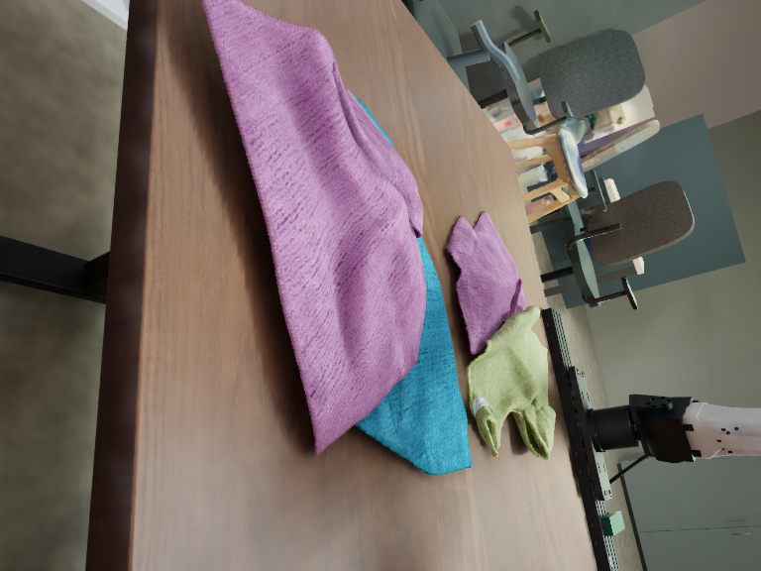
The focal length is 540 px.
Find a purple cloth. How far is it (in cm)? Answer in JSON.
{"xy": [348, 315], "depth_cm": 34.7}
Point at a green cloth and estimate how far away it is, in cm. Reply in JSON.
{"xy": [512, 348], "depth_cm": 66.2}
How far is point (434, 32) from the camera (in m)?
1.827
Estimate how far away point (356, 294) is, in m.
0.353
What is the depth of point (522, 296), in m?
0.765
